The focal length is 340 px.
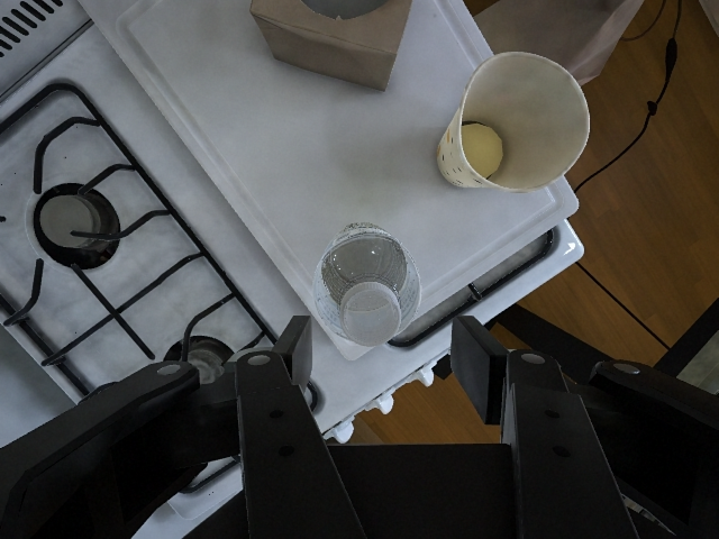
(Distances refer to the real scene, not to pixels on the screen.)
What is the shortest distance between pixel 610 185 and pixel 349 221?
1382 mm

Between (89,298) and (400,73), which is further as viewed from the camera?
(89,298)

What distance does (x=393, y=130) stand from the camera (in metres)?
0.328

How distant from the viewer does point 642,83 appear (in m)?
1.232

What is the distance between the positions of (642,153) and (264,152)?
1523mm

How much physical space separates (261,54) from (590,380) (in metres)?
0.357

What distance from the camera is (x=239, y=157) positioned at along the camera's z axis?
1.083ft

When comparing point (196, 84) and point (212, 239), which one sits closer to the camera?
point (196, 84)

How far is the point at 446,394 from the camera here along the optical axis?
1.432 m

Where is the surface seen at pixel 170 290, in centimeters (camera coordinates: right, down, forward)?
(-23.2, 2.5, 41.7)

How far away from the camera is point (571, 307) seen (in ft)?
4.517

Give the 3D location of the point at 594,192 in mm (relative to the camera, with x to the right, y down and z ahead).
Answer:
(896, -293, 1297)

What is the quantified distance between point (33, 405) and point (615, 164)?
170.7cm

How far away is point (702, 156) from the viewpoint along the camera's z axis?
128.3 cm

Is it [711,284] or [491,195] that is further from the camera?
[711,284]

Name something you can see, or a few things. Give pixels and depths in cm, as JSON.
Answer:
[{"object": "coffee cup", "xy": [546, 117], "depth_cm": 25.6}, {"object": "water bottle", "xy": [379, 265], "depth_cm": 17.0}, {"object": "knob", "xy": [385, 405], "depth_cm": 46.1}, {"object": "burner grate", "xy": [103, 174], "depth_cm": 34.5}]

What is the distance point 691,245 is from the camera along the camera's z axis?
4.407 ft

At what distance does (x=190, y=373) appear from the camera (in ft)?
0.255
